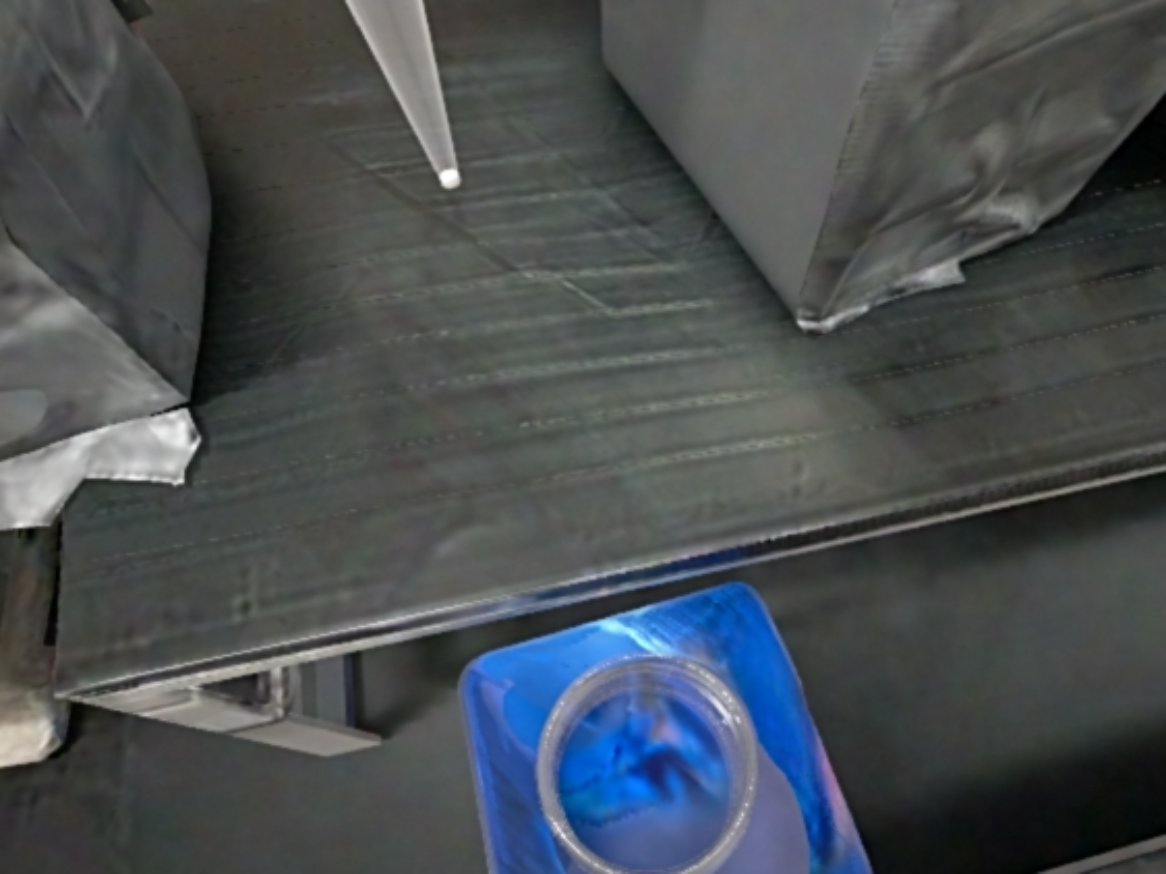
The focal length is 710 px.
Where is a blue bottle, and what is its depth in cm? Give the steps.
Pixel: (578, 777)
Edges: (482, 836), (819, 738)
Size in the image = sqrt((819 - 482)^2 + (836 - 738)^2) = 351 px
Real size ≈ 7.2 cm
Depth = focal length * real size / size in the image = 710 * 7.2 / 351 = 14.6 cm
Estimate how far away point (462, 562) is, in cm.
15.8
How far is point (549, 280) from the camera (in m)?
0.193
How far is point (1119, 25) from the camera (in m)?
0.140
